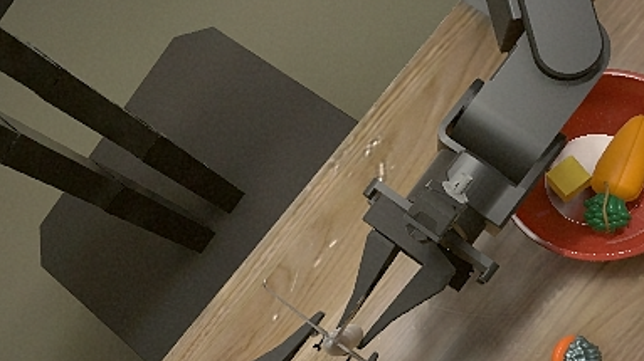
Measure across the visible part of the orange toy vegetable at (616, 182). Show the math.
Real size ≈ 10.4 cm
Endpoints: (598, 231), (642, 115)
Size in pixels = √((642 − 598)² + (231 − 115)²) = 124 px
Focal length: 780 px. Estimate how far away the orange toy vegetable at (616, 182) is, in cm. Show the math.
Distance from the camera = focal length × real size / size in pixels = 780 × 10.4 / 124 = 65.4 cm
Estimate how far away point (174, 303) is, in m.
1.509
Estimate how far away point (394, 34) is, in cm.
171.9
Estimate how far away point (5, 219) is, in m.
1.987
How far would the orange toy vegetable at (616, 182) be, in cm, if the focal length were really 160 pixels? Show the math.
Distance from the camera = focal length × real size / size in pixels = 160 × 10.4 / 124 = 13.4 cm
